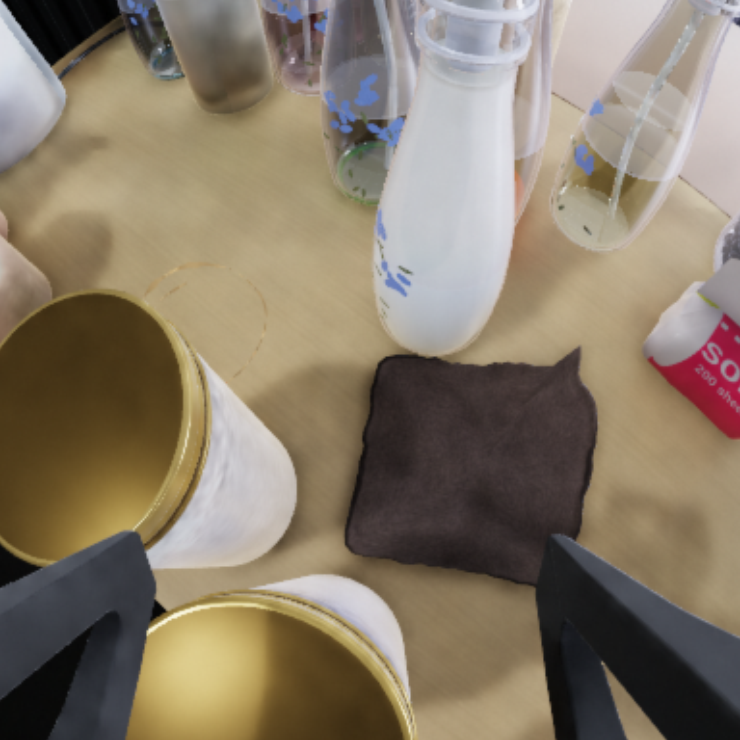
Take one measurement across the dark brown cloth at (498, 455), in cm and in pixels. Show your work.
Actual size ≈ 13.9 cm
Edges: (362, 432), (591, 472)
Apparent size = √((591 − 362)² + (472 − 432)²) = 232 px
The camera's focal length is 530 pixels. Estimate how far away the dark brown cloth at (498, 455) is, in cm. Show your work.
Distance = focal length × actual size / apparent size = 530 × 13.9 / 232 = 31.8 cm
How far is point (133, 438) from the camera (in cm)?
13.4
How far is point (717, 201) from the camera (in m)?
0.352
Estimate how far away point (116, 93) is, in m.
0.383
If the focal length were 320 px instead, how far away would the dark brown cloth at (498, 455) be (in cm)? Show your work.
Distance = focal length × actual size / apparent size = 320 × 13.9 / 232 = 19.2 cm
